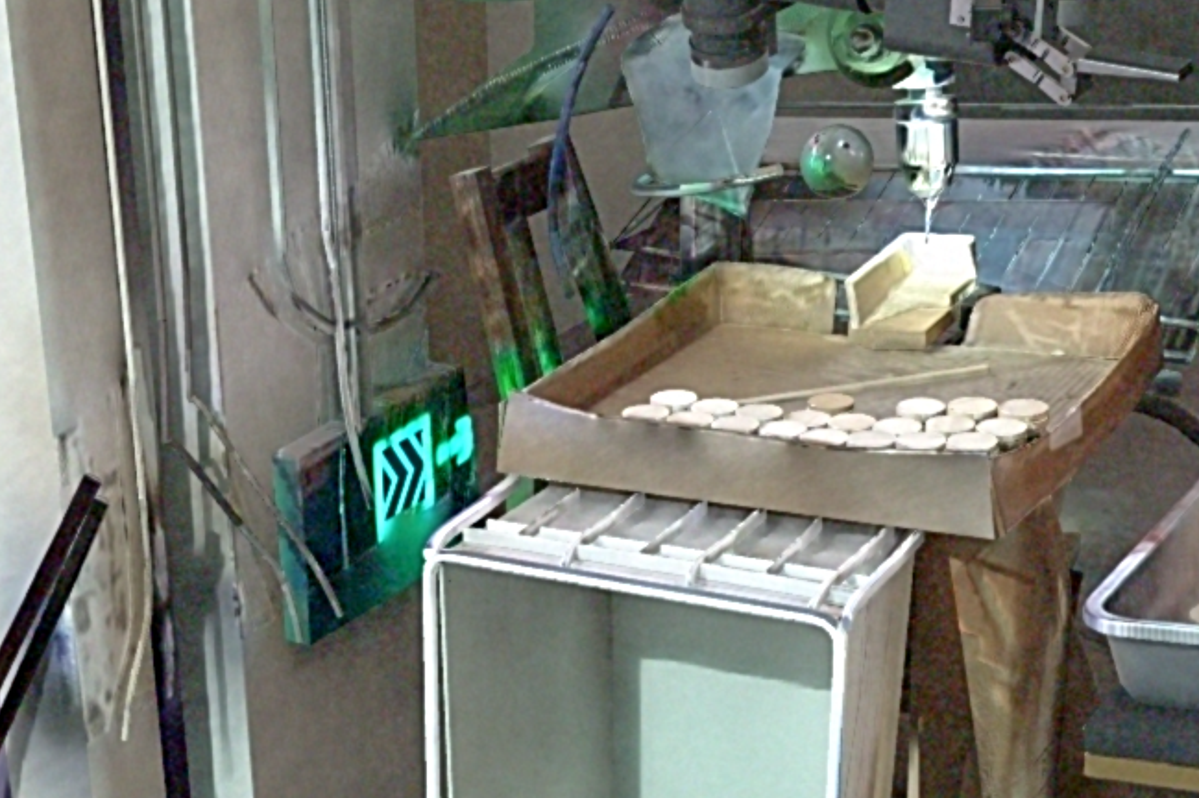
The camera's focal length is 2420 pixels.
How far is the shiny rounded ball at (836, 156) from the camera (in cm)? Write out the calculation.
Actual span: about 6.0 cm
Edges: (836, 123), (836, 199)
Span in the image = 199 - 123 = 76 px
Distance from the camera = focal length * actual span / span in the image = 2420 * 6.0 / 76 = 191.1 cm
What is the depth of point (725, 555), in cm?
172.5
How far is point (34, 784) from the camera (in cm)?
221.2
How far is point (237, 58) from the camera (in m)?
2.081
